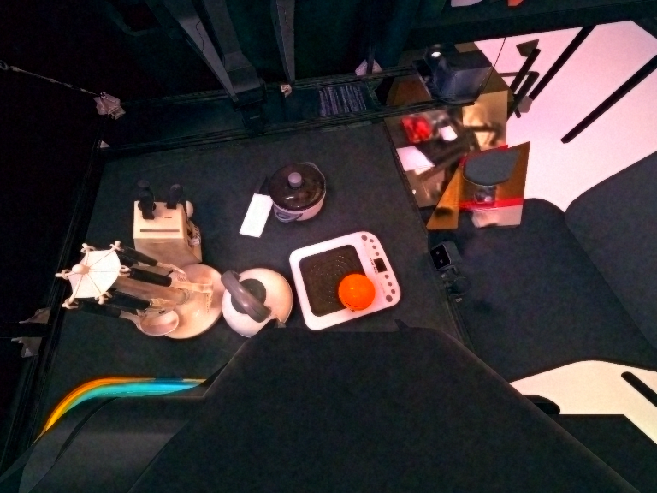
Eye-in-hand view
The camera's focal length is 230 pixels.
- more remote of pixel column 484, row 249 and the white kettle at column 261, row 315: pixel column 484, row 249
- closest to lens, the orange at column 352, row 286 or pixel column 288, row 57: pixel column 288, row 57
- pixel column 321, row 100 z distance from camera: 0.660m
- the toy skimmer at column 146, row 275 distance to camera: 0.280m
